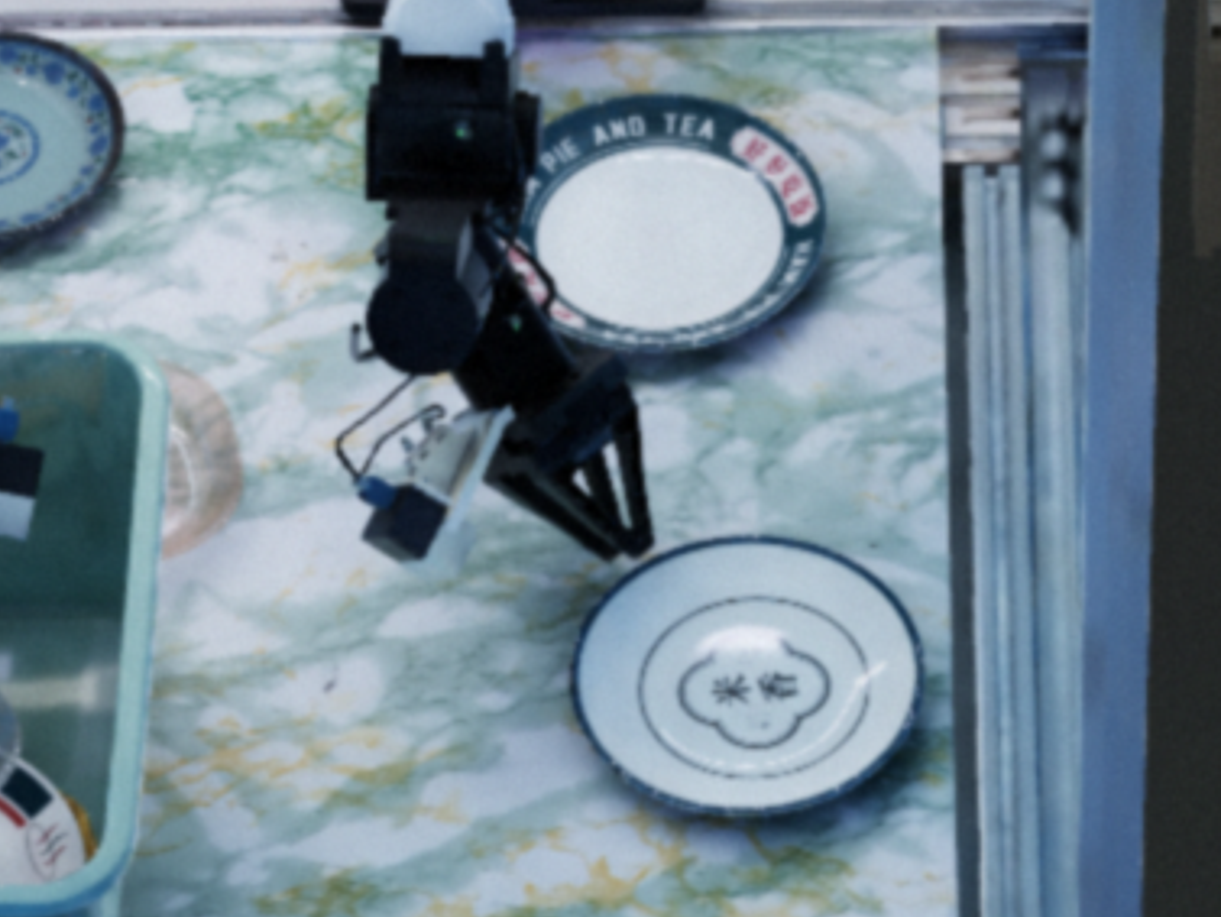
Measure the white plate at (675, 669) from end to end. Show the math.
True size: about 18.1 cm
Endpoints: (570, 675), (926, 675)
Apparent size = 926 - 570 = 356 px
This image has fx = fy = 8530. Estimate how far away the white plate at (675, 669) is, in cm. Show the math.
Distance from the camera = focal length * true size / apparent size = 8530 * 18.1 / 356 = 433.7 cm
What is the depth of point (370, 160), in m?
4.284
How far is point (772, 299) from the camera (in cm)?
449.8
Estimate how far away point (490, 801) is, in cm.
430.4
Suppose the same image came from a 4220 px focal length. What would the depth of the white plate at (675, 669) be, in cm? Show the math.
Distance from the camera = focal length * true size / apparent size = 4220 * 18.1 / 356 = 214.6 cm
